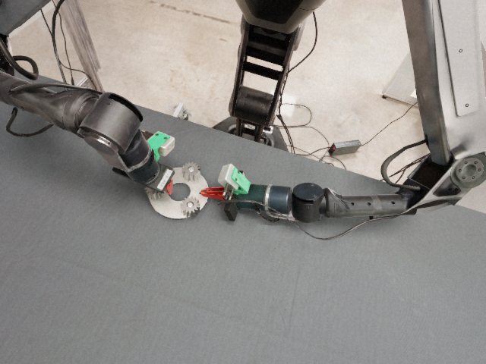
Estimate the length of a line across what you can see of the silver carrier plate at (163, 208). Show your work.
Physical span ≈ 9.3 cm
Edge pixels: (153, 197), (187, 218)
Span in pixels = √((187 - 153)² + (218 - 197)²) = 40 px
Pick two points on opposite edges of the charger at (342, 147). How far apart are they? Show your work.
Physical span ≈ 22.3 cm
Edge pixels: (328, 149), (360, 145)
Span in pixels = √((360 - 328)² + (149 - 145)²) = 32 px
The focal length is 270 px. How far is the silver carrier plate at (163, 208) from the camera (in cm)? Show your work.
Distance = focal length × physical span / span in pixels = 270 × 9.3 / 40 = 62.8 cm
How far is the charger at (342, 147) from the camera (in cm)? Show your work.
Distance = focal length × physical span / span in pixels = 270 × 22.3 / 32 = 188.2 cm
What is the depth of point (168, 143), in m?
0.529
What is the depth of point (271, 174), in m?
0.696
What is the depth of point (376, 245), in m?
0.630
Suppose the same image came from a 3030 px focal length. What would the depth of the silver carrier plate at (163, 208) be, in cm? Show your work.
Distance = focal length × physical span / span in pixels = 3030 × 9.3 / 40 = 704.5 cm
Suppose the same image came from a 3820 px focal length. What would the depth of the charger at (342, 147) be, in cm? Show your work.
Distance = focal length × physical span / span in pixels = 3820 × 22.3 / 32 = 2662.1 cm
